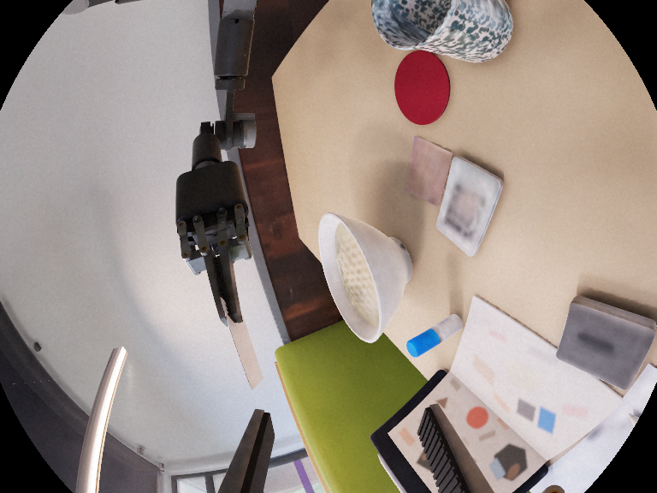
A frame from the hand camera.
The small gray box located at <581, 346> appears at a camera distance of 4 inches.
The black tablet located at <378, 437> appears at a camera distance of 13 inches.
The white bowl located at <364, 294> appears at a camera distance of 14 inches.
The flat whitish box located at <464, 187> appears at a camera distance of 8 inches.
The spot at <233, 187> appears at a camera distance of 10 inches.
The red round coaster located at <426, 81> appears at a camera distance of 8 inches.
